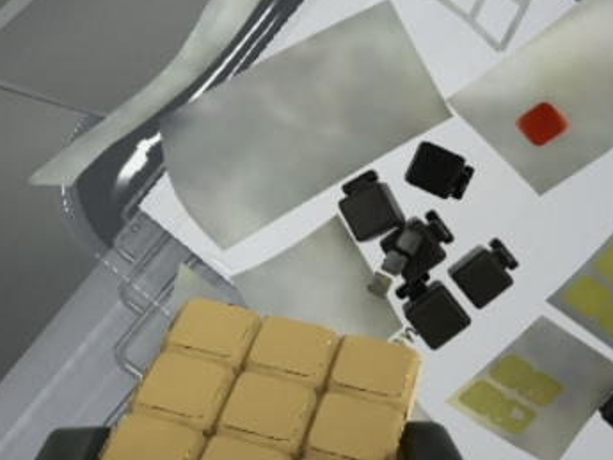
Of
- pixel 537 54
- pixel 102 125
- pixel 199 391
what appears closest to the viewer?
pixel 199 391

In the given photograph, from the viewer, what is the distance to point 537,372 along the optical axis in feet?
1.49

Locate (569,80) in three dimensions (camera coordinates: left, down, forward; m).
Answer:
(-0.110, -0.062, 0.440)

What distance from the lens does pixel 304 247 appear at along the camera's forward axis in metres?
0.46

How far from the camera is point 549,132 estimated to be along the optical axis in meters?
0.44

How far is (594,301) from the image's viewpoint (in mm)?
453

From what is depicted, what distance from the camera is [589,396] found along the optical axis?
457 millimetres

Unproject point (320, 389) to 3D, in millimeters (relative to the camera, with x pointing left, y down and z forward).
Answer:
(-2, 19, 122)

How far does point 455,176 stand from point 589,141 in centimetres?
6.0

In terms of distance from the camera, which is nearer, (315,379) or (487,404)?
(315,379)

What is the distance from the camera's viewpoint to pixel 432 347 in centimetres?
43.9

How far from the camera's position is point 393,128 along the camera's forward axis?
1.474 ft

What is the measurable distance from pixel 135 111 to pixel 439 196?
0.427 feet

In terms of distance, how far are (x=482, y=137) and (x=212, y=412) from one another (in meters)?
0.34

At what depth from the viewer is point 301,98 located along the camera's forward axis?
1.469 feet

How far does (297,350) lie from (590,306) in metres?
0.35

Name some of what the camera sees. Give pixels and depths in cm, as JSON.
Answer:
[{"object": "large grey sheet", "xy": [279, 128], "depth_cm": 44.9}]

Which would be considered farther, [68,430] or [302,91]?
[302,91]
